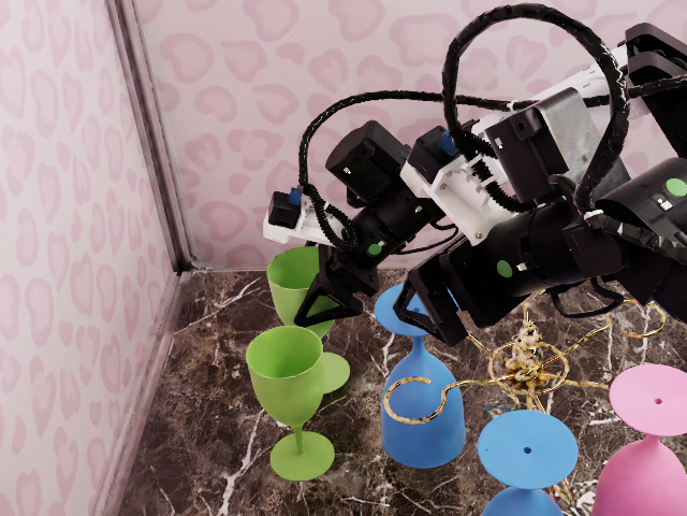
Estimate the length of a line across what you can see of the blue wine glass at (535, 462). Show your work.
Physical span: about 7.1 cm
Edges: (480, 462), (576, 462)
Span in the image = 576 - 480 = 96 px
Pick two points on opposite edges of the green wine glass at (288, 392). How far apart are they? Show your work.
Physical span: about 18.4 cm
Edges: (281, 325), (298, 481)
Span in the image = sqrt((298 - 281)^2 + (481 - 325)^2) = 157 px
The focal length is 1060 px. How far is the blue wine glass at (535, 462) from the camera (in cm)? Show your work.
Depth = focal length * physical span / span in the image = 1060 * 7.1 / 96 = 78.4 cm
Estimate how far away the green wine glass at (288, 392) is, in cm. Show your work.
Depth = focal length * physical span / span in the image = 1060 * 18.4 / 157 = 124.2 cm
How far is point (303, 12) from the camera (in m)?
1.349
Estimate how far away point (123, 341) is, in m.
1.350
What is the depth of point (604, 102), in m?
0.980
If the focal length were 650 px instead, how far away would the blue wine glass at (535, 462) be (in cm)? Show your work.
Depth = focal length * physical span / span in the image = 650 * 7.1 / 96 = 48.1 cm
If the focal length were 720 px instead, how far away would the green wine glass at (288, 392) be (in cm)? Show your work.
Depth = focal length * physical span / span in the image = 720 * 18.4 / 157 = 84.4 cm
